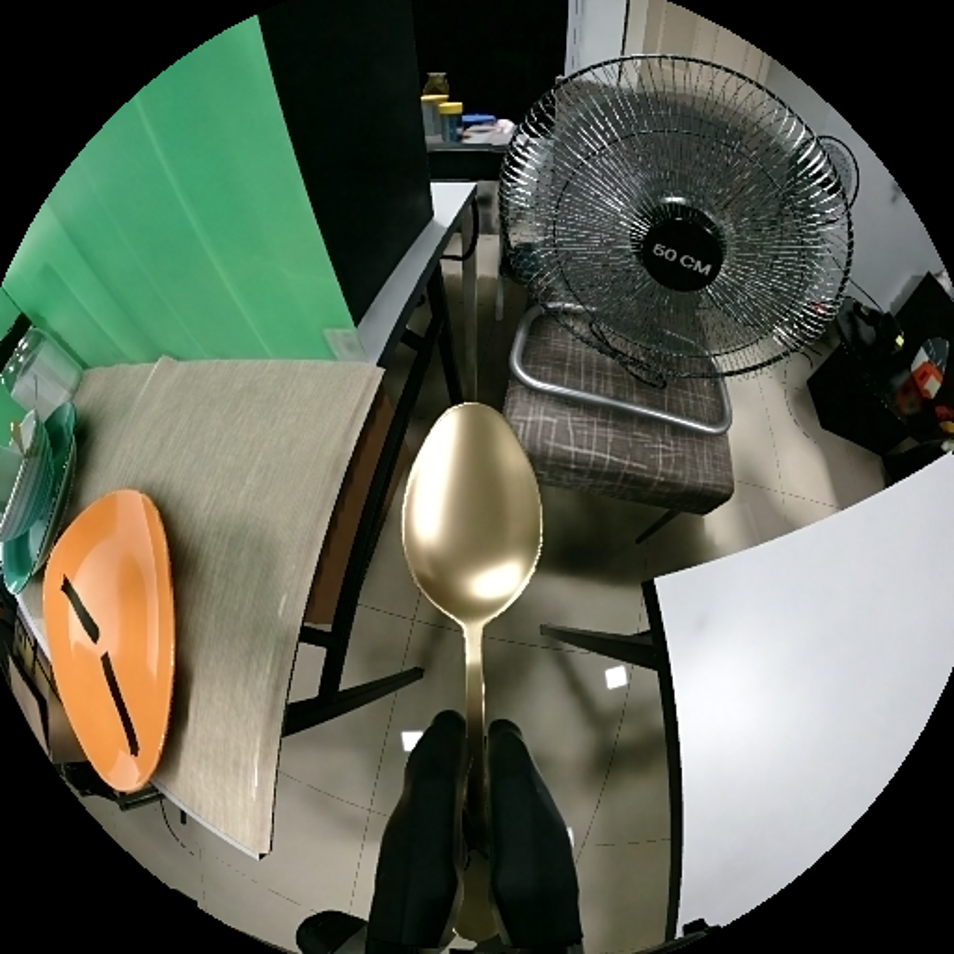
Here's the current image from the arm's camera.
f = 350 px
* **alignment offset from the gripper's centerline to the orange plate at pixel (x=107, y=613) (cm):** left 28.9; down 4.7
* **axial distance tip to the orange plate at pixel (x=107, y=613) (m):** 0.051
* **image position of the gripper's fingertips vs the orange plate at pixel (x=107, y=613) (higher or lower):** lower
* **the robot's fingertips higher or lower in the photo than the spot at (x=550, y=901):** higher
